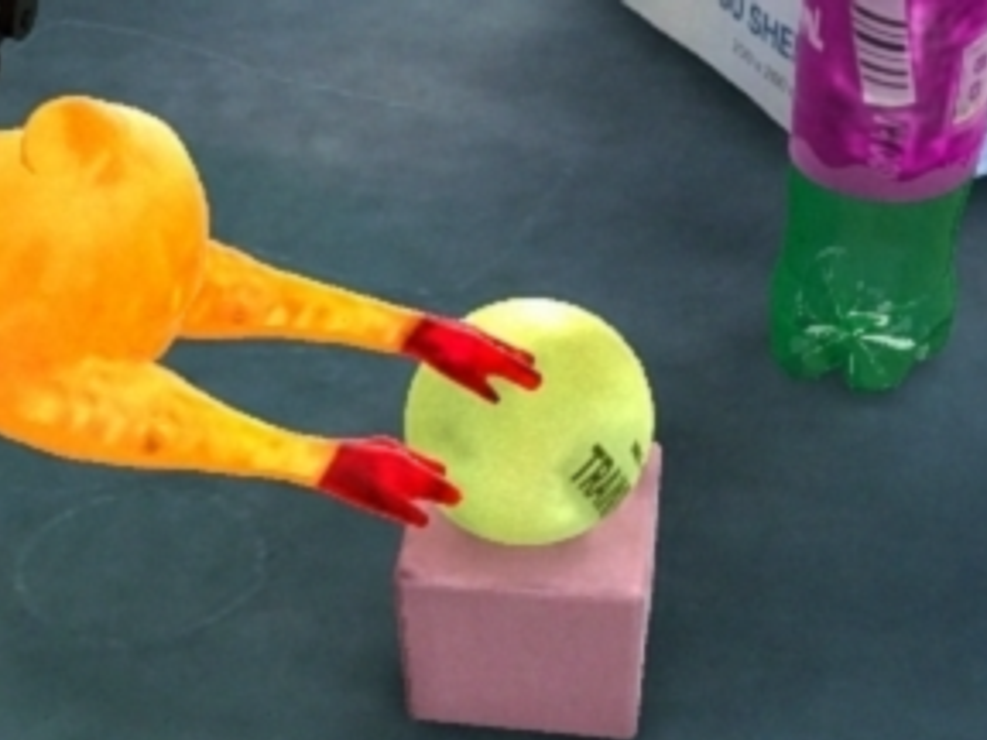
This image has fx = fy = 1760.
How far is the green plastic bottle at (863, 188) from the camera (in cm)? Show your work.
Real span ≈ 5.7 cm
Edges: (788, 180), (965, 200)
Span in pixels = √((965 - 788)² + (200 - 180)²) = 178 px
Depth = focal length × real span / span in pixels = 1760 × 5.7 / 178 = 56.4 cm
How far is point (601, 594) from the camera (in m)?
0.481
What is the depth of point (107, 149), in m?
0.380
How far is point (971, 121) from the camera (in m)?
0.557
